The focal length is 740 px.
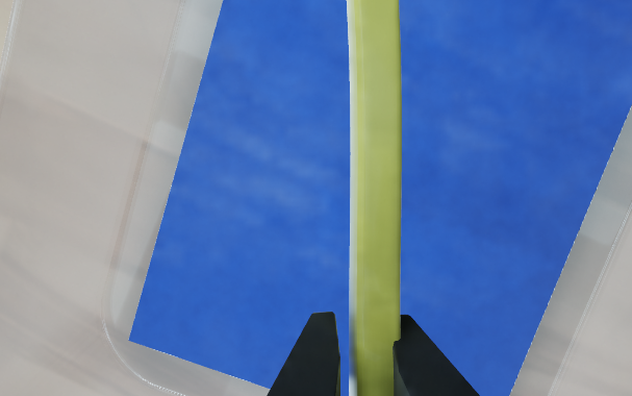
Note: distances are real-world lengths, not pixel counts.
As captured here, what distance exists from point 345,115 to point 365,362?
0.376 ft

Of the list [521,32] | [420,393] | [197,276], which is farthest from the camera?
[197,276]

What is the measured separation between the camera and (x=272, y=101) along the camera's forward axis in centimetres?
21.7

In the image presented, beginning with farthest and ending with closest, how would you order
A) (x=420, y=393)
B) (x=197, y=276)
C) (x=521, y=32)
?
1. (x=197, y=276)
2. (x=521, y=32)
3. (x=420, y=393)

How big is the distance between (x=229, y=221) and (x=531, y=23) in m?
0.10

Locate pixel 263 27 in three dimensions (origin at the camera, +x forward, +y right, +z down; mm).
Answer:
(213, -15, -49)

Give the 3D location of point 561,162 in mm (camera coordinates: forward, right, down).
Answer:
(213, 71, -10)

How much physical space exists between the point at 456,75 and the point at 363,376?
121 millimetres

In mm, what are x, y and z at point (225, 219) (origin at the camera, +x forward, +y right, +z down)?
(226, -28, 7)

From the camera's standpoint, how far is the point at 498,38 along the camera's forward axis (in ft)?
0.68

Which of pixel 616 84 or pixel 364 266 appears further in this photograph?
pixel 616 84

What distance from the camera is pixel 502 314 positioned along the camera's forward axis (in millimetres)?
224

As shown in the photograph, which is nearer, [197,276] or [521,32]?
[521,32]

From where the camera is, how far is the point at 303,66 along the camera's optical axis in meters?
0.21

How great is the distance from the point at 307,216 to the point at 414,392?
126mm

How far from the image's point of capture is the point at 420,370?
0.10 meters

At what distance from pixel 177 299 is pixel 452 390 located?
14.7 centimetres

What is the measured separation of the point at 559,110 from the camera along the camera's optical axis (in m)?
0.21

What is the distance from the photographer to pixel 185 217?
227mm

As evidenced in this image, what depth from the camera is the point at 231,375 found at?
0.778 feet

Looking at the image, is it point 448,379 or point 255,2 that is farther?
point 255,2

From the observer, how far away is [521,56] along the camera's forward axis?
20.7 cm

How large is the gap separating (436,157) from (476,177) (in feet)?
0.04
